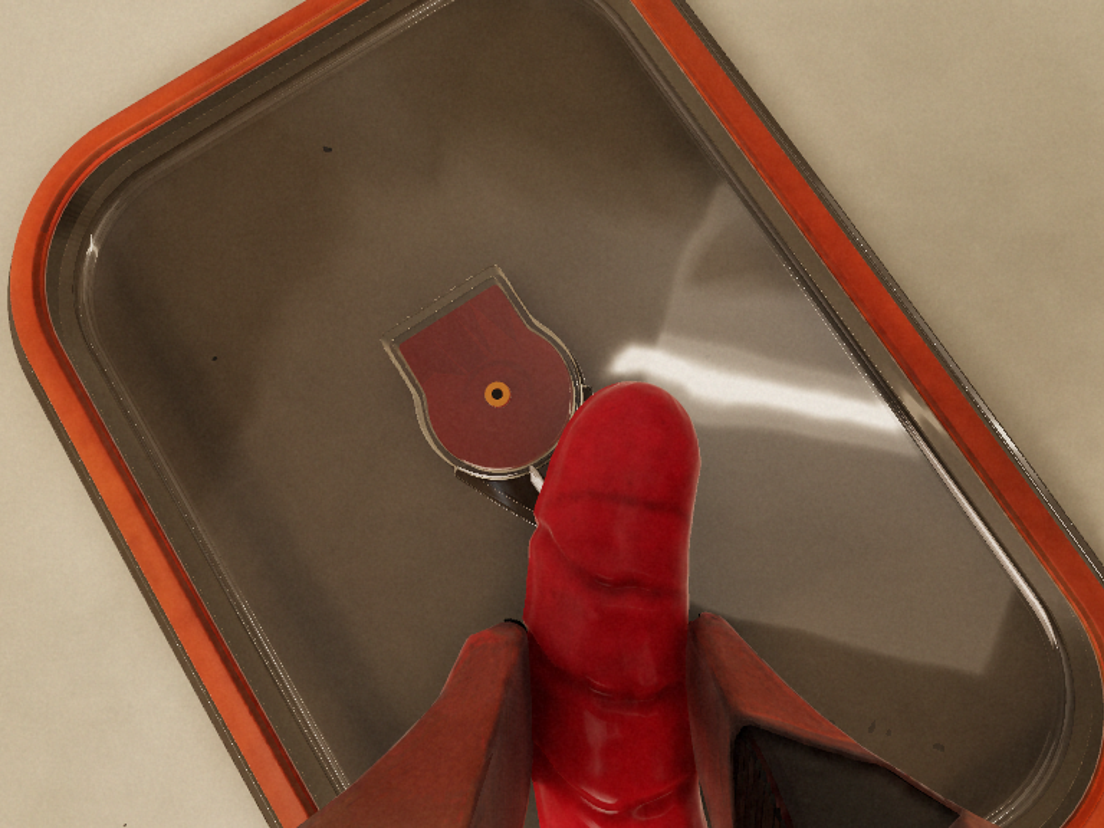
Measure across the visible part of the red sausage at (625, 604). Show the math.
Physical span ≈ 2.7 cm
Endpoints: (524, 606), (688, 604)
Span in pixels = sqrt((688 - 524)^2 + (606 - 604)^2) = 164 px
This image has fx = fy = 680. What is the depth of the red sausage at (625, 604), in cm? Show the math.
Distance = focal length * physical span / span in pixels = 680 * 2.7 / 164 = 11.2 cm
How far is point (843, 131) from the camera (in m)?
0.148
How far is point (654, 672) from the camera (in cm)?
10.6
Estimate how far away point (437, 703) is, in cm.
9.0
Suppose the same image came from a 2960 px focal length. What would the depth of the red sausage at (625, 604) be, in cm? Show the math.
Distance = focal length * physical span / span in pixels = 2960 * 2.7 / 164 = 48.7 cm
